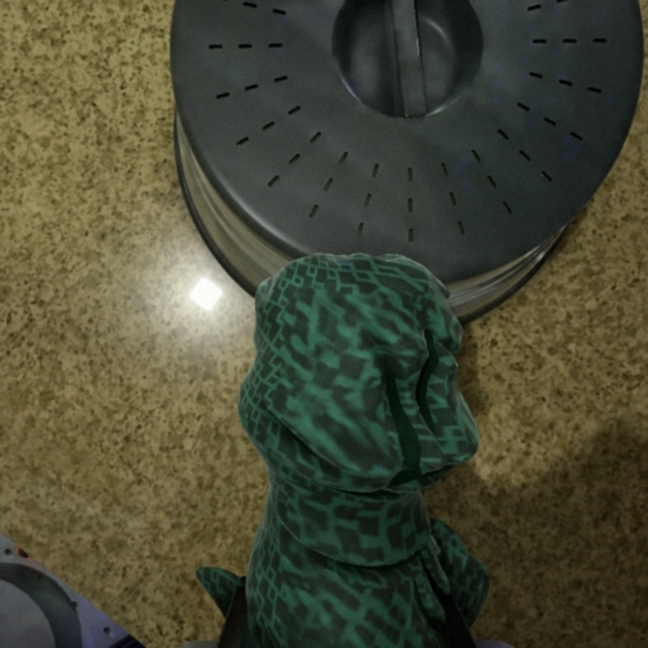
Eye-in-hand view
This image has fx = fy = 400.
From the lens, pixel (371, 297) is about 109 mm away.
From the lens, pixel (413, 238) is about 176 mm away.
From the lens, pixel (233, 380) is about 261 mm away.
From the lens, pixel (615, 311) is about 259 mm away.
